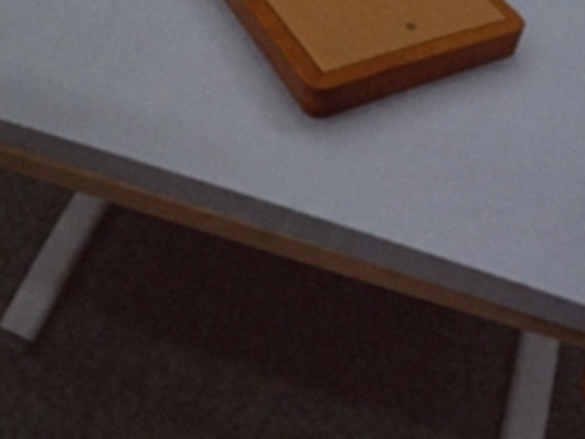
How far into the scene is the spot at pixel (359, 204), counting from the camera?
around 24.0 centimeters

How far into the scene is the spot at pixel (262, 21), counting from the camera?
around 26.6 centimeters

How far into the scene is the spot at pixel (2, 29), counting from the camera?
around 29.7 centimeters

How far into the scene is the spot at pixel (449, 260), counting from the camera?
around 22.8 centimeters

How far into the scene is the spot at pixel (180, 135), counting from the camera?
around 25.7 centimeters

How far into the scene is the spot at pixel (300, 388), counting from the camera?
around 80.3 centimeters

